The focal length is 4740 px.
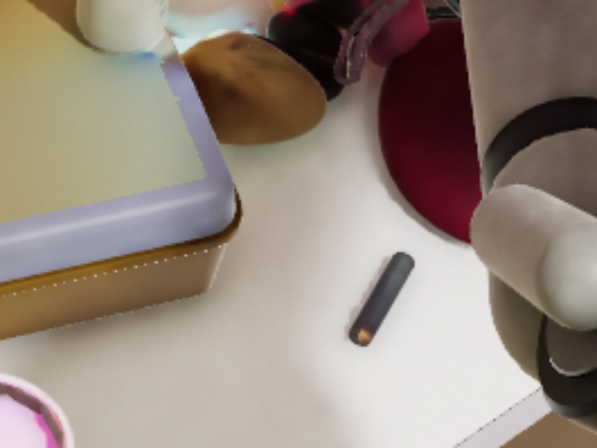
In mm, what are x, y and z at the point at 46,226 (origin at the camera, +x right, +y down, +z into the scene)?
(-97, 1, 1827)

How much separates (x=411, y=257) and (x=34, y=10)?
0.180 m

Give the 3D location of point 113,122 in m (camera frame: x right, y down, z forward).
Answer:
(-0.072, -0.040, 1.860)

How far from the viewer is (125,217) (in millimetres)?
1834

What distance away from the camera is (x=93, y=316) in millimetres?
1885

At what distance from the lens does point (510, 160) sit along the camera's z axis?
1629 mm

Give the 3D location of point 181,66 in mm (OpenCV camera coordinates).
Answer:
(-46, -62, 1881)

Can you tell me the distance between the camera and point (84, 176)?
1.843 metres

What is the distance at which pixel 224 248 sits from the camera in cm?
187.5

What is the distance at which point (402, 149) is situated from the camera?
6.322 feet

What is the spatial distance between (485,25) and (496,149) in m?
0.075

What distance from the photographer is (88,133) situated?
185.6 centimetres

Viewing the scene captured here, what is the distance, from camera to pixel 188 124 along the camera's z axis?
186.1cm

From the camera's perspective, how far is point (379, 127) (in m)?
1.943
